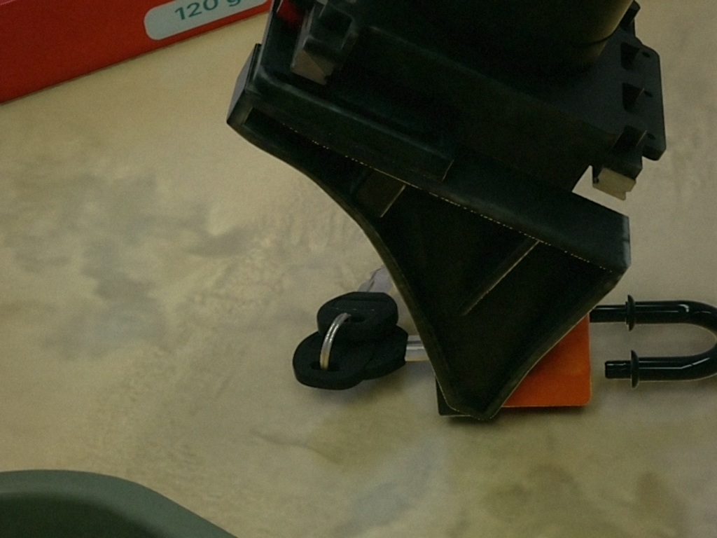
Answer this for the image: the spot at pixel column 29, row 244 closer to the camera than the spot at pixel column 524, row 291? No.
Checking: how far is the spot at pixel column 235, row 255 from my camera right now? Report lengths in millimetres. Digits only. 620
distance from camera to the spot at pixel column 281, row 354? Report lengths in millimetres. Digits only. 575
Camera-to-spot at pixel column 59, row 323 range? Report lengths in millimetres. Digits only. 604
Tell me the distance from the viewpoint to the spot at pixel column 344, row 249. Report lengths in millimetres. Digits only. 614
